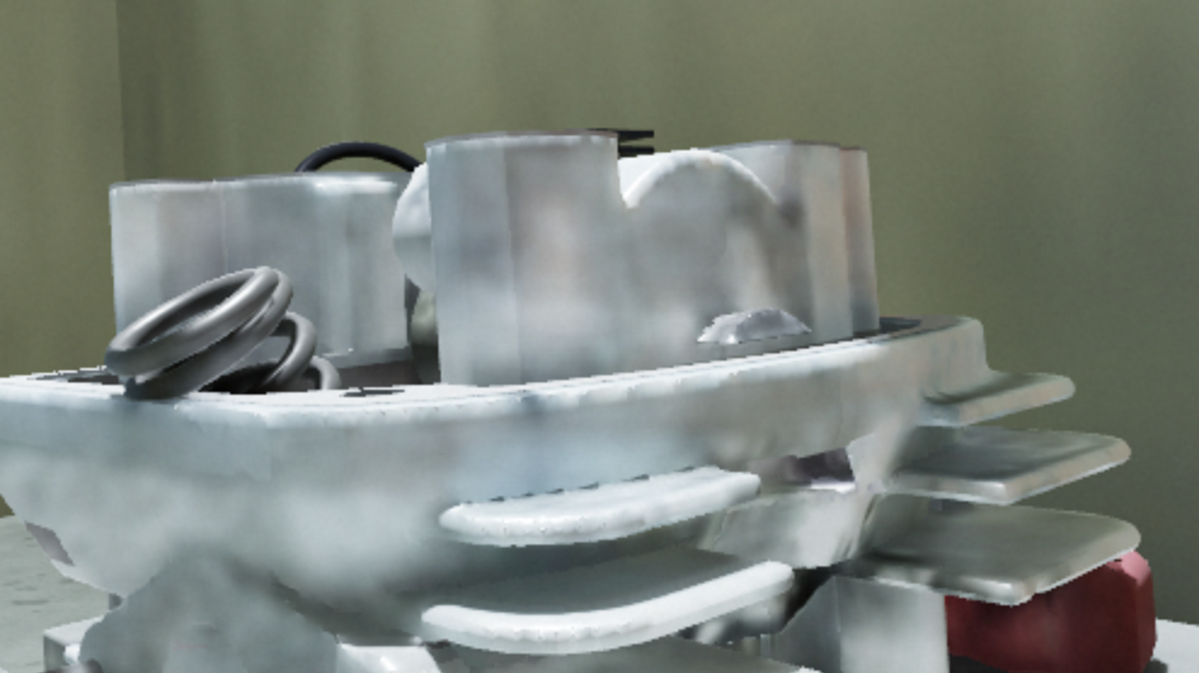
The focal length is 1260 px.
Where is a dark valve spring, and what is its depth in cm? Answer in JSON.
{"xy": [248, 325], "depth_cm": 13.9}
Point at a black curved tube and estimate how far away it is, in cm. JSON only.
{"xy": [325, 158], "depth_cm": 133.1}
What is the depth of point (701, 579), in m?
0.120
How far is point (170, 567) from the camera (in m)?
0.142
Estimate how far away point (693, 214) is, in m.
0.155
